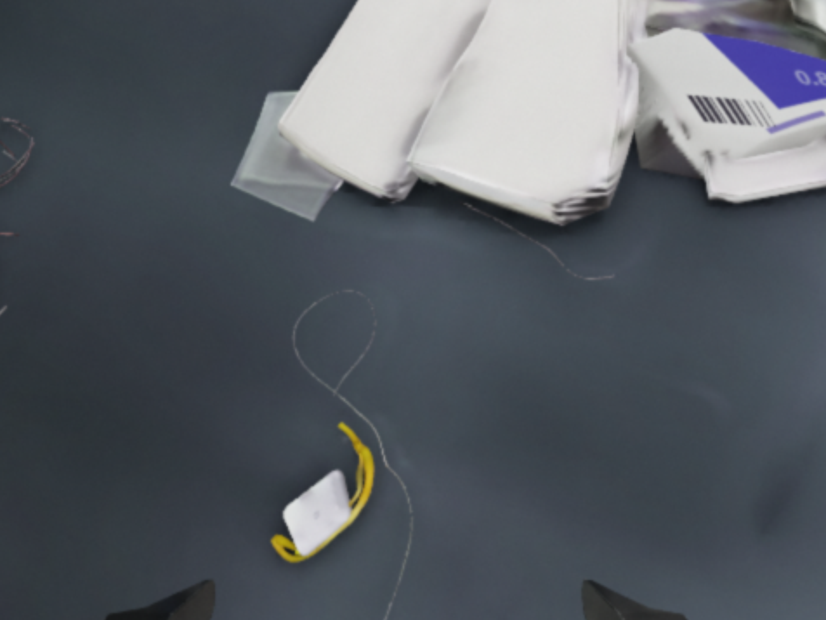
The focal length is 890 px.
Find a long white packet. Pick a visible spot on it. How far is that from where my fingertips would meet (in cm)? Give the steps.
Where the fingertips would meet: at (398, 582), depth ≈ 20.6 cm
Long white packet: at (507, 138), depth ≈ 31.6 cm
Ahead = object depth - fingertip depth = 31.6 - 20.6 = 11.0 cm
Right of the fingertips ≈ 3.7 cm
Down from the fingertips ≈ -12.9 cm
Straight-line distance = √(ahead² + right² + down²) = √(11.0² + 3.7² + (-12.9)²) = 17.4 cm
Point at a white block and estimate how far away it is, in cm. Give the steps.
Position in the image: (306, 516)
Opposite edges: (310, 488), (355, 517)
Apparent size = √((355 - 310)² + (517 - 488)²) = 54 px
True size ≈ 1.7 cm
Depth = focal length × true size / apparent size = 890 × 1.7 / 54 = 28.0 cm
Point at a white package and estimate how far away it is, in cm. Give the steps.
Position in the image: (724, 85)
Opposite edges: (741, 157), (760, 41)
Apparent size = √((760 - 741)² + (157 - 41)²) = 118 px
True size ≈ 4.0 cm
Depth = focal length × true size / apparent size = 890 × 4.0 / 118 = 30.2 cm
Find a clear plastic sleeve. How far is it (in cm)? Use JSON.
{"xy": [304, 197], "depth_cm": 33.0}
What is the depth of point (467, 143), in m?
0.314
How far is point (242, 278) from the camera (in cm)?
32.1
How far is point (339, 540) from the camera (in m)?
0.289
